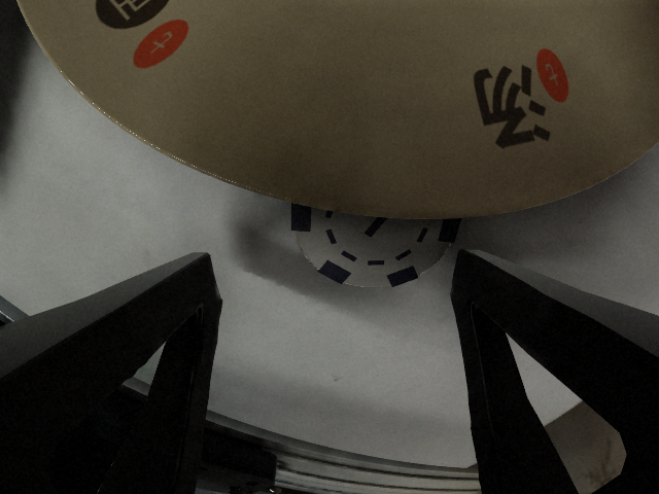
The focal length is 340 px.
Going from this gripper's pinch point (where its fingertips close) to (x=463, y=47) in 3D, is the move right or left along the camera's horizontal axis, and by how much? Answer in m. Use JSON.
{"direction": "right", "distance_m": 0.022}

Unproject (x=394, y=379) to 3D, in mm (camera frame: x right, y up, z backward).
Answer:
(24, -49, -116)

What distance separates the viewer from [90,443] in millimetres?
109

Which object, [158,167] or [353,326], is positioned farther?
[353,326]

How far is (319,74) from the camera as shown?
5.2 centimetres

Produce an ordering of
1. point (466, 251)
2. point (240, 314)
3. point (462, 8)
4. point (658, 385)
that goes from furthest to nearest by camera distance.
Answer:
point (240, 314)
point (466, 251)
point (462, 8)
point (658, 385)

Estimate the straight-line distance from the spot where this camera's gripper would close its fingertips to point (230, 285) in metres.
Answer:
0.034

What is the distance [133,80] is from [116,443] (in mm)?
155

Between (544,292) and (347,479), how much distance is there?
0.701 ft

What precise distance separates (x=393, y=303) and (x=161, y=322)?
64mm

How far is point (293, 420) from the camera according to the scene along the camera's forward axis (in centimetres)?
13.7

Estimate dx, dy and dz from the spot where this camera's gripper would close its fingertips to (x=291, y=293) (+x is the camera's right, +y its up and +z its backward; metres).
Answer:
(-0.012, -0.006, -0.017)

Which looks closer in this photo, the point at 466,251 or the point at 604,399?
the point at 604,399

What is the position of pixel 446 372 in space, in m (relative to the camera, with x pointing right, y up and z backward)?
(0.043, -0.046, -0.114)

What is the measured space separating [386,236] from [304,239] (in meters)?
0.019

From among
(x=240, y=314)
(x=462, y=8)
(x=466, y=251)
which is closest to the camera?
(x=462, y=8)

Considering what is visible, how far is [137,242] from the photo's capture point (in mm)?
84

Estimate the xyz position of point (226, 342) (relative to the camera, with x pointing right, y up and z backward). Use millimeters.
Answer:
(-35, -32, -106)

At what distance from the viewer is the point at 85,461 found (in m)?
0.102

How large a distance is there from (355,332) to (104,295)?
7.5cm

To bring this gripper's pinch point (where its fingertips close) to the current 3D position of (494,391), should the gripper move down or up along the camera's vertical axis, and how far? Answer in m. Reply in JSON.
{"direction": "down", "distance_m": 0.022}

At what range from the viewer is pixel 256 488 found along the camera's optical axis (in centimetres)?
15.5

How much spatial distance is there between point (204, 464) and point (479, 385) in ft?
0.473

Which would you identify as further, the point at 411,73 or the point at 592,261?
the point at 592,261

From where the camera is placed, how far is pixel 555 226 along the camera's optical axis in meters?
0.078

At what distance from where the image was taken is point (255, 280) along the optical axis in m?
0.090

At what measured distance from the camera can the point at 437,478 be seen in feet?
0.688
